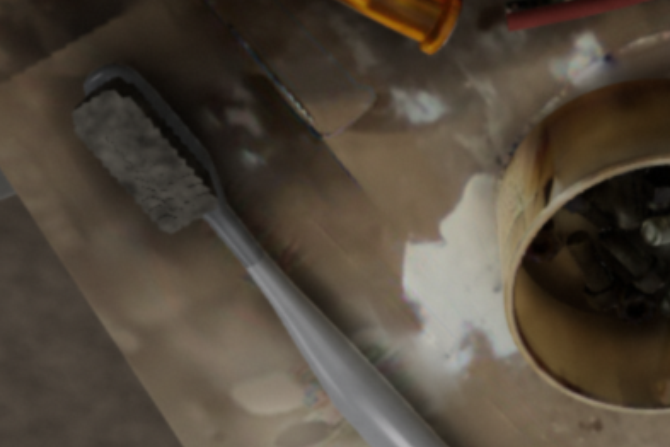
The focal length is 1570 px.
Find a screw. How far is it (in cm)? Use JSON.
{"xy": [646, 272], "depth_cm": 31.9}
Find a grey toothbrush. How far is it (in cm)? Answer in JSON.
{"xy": [157, 179], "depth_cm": 30.2}
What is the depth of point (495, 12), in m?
0.299
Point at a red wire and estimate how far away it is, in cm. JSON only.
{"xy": [577, 7], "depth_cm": 29.4}
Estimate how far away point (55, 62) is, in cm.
30.5
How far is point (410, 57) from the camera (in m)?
0.304
